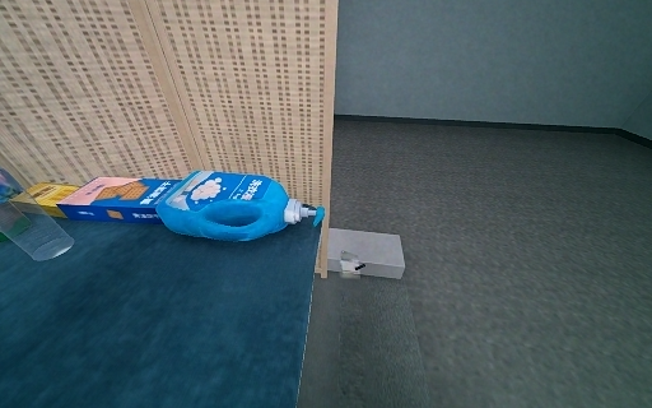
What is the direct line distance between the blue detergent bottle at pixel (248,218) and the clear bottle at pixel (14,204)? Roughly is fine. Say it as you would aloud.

thirty-two centimetres

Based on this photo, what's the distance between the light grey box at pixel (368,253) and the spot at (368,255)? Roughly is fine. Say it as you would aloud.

two centimetres

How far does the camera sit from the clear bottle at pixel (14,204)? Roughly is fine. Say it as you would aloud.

thirty-three centimetres

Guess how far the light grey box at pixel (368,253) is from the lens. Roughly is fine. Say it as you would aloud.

one hundred twenty-one centimetres

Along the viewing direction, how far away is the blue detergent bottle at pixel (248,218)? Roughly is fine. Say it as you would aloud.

thirty-nine centimetres

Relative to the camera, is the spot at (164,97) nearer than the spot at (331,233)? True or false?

true

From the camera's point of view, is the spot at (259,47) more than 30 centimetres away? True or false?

true

